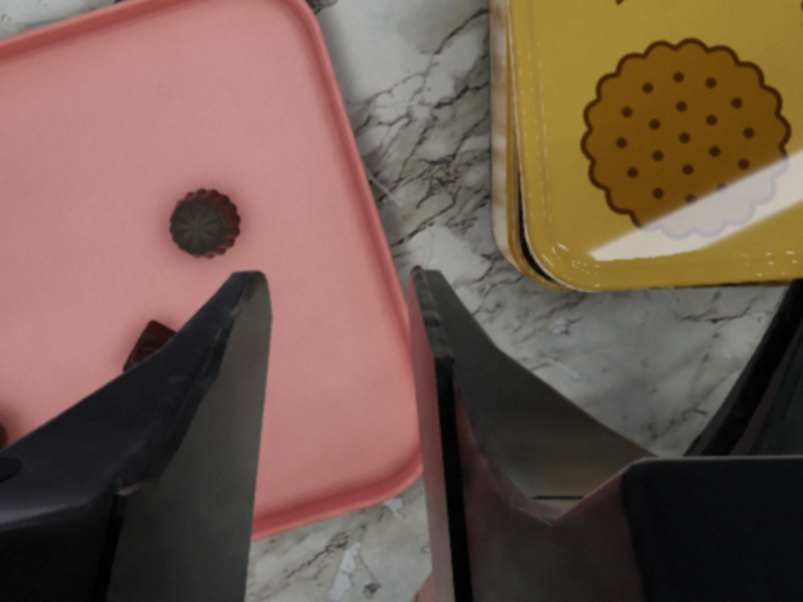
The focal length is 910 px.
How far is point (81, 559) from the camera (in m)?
0.064
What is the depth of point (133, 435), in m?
0.085
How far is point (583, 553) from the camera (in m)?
0.043
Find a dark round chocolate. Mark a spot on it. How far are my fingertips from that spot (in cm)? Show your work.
Where the fingertips would meet: at (337, 266), depth ≈ 14.2 cm
Dark round chocolate: at (200, 216), depth ≈ 35.6 cm
Ahead = object depth - fingertip depth = 35.6 - 14.2 = 21.4 cm
Right of the fingertips ≈ -6.2 cm
Down from the fingertips ≈ -0.3 cm
Distance = √(ahead² + right² + down²) = √(21.4² + (-6.2)² + (-0.3)²) = 22.3 cm
